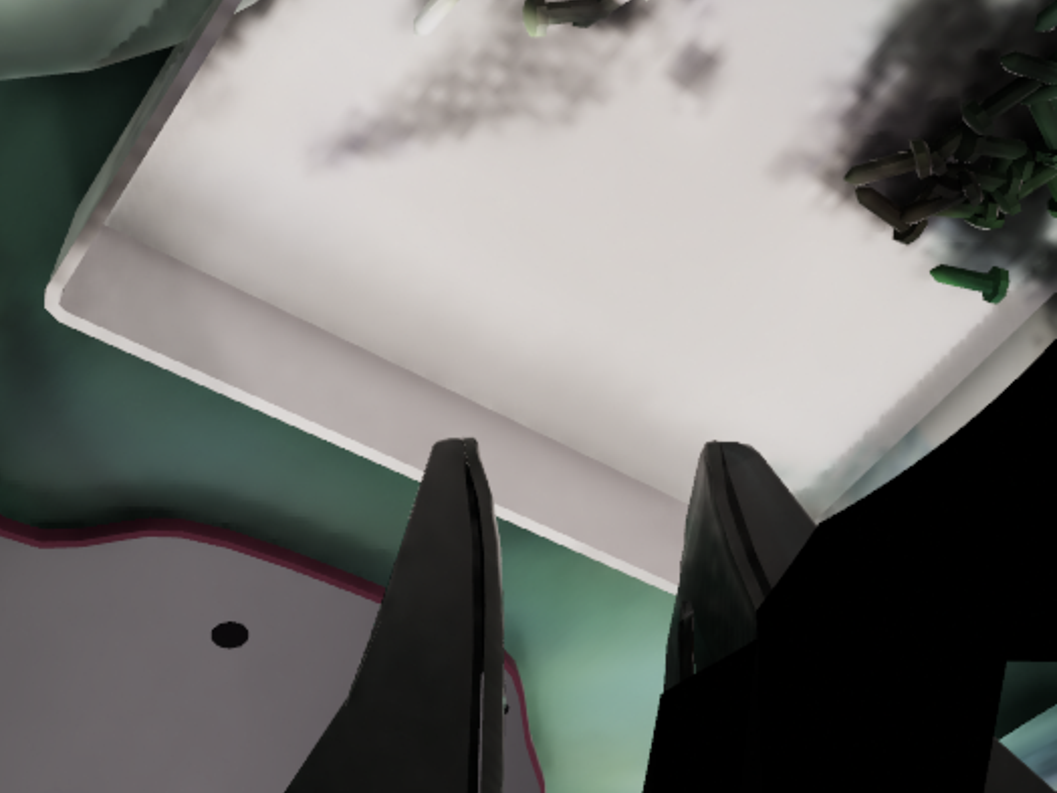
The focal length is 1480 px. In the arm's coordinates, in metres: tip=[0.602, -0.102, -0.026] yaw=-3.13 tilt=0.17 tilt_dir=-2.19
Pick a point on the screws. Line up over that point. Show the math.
Screws: pixel (971, 134)
Spot straight below the gripper: (476, 139)
Error right in the image ≈ 0.056 m
Error up in the image ≈ 0.000 m
Image right, in the arm's axes = (cos(yaw), sin(yaw)) = (cos(-3.13), sin(-3.13)) = (-1.000, -0.012)
Image up, in the arm's axes = (-sin(yaw), cos(yaw)) = (0.012, -1.000)
Move = error right · image right + error up · image up = 0.056 · (-1.000, -0.012) + 0.000 · (0.012, -1.000) = (-0.056, -0.001) m
New position = tip + move = (0.602, -0.102) + (-0.056, -0.001) = (0.546, -0.103) m
Length of the move = √((-0.056)² + (-0.001)²) = 0.056 m
Lined up already (within 0.02 m)? 0.056 ≥ 0.02, so no
